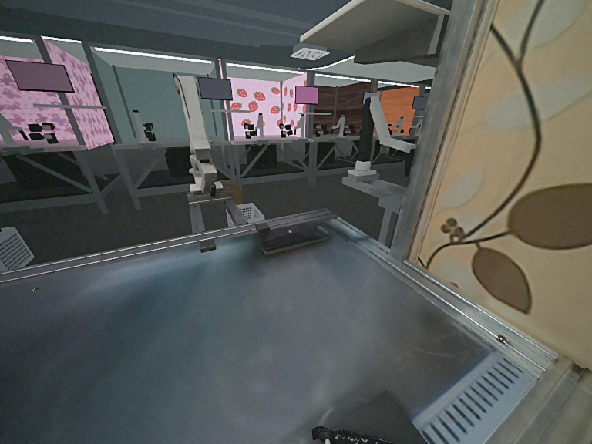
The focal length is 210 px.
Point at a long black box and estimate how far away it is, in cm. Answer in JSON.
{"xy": [266, 245], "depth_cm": 41.5}
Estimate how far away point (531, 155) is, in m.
0.236
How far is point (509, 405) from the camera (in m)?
0.200
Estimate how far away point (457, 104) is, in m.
0.290
